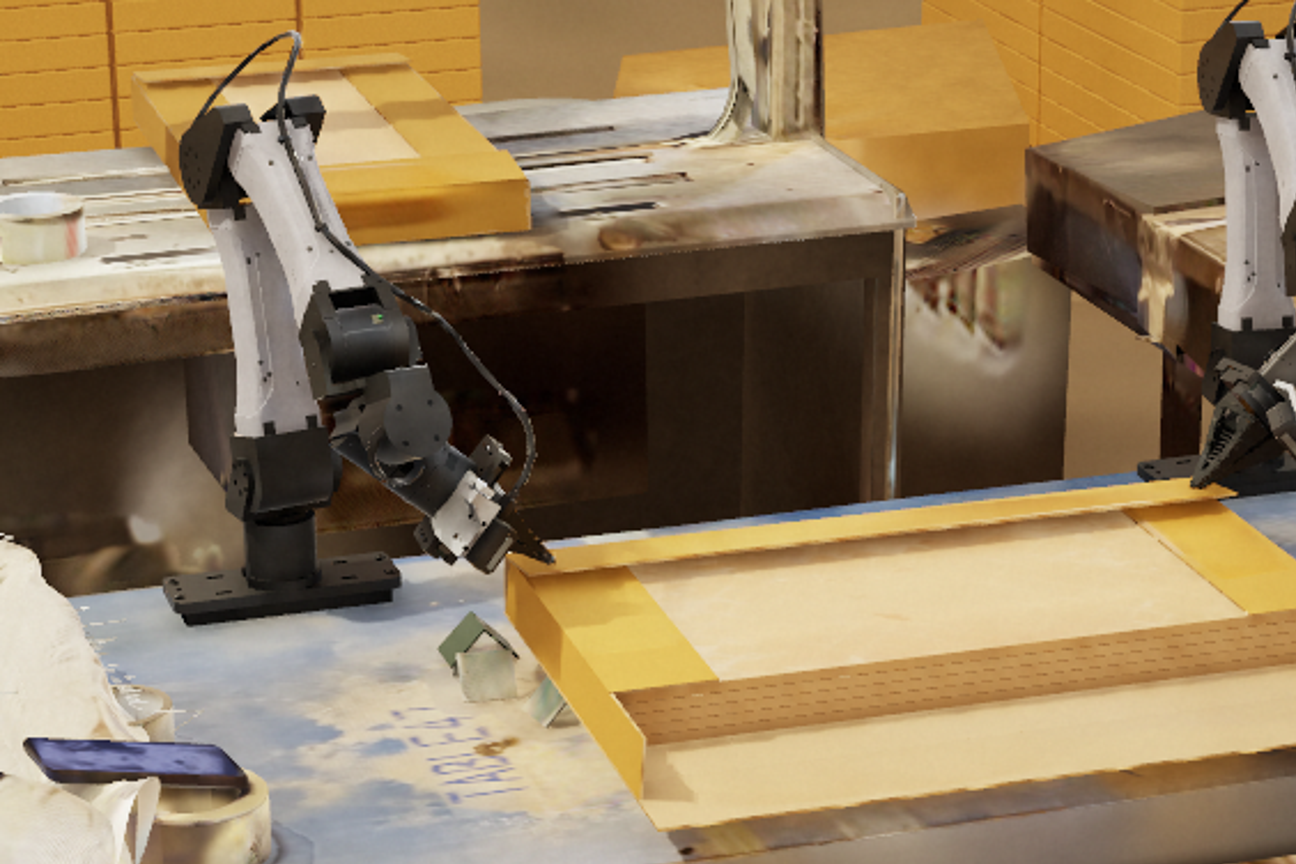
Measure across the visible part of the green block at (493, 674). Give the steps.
Real span ~ 4.5 cm
Opposite edges: (459, 678), (514, 673)
Span in pixels = sqrt((514 - 459)**2 + (678 - 673)**2) = 55 px
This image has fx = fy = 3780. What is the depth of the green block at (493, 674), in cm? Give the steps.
Distance from the camera = focal length * real span / span in pixels = 3780 * 4.5 / 55 = 309.3 cm
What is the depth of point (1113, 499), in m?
3.238
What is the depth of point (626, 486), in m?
4.204
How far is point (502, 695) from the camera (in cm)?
307.5
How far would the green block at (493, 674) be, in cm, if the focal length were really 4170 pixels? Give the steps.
Distance from the camera = focal length * real span / span in pixels = 4170 * 4.5 / 55 = 341.2 cm
